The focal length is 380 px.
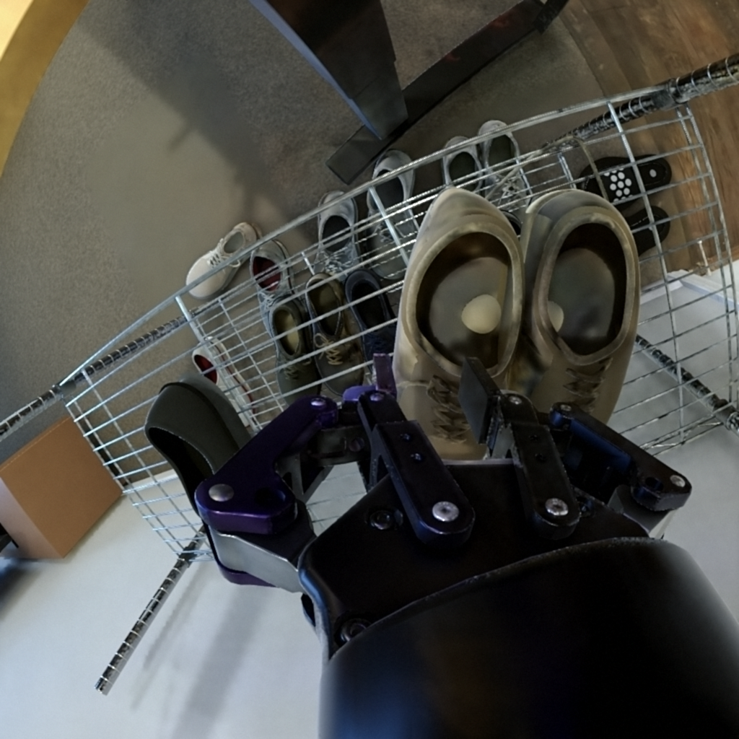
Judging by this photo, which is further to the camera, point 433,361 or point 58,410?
point 58,410

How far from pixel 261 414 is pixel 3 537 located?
119.7 cm

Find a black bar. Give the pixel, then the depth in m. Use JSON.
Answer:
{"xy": [553, 11], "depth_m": 0.200}

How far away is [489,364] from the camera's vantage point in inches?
12.58

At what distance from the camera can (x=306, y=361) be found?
81.0cm

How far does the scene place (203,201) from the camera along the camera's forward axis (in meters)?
0.901

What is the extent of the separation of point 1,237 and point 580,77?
7.182 ft

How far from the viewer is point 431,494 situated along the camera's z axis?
0.076m

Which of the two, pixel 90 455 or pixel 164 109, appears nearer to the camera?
pixel 164 109

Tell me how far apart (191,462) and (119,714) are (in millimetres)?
484

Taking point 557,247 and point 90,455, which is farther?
point 90,455

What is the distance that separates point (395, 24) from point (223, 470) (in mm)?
1021

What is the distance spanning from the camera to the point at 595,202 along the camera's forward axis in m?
0.202

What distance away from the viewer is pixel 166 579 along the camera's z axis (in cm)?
53.8

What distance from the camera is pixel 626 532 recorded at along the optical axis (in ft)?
0.233

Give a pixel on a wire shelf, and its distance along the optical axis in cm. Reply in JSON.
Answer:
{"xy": [693, 84], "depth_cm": 17.2}

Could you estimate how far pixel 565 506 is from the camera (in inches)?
2.85

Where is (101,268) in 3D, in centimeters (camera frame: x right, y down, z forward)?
(-90.1, -33.8, 103.3)

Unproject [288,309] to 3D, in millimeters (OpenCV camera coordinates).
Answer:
(-159, -116, 728)
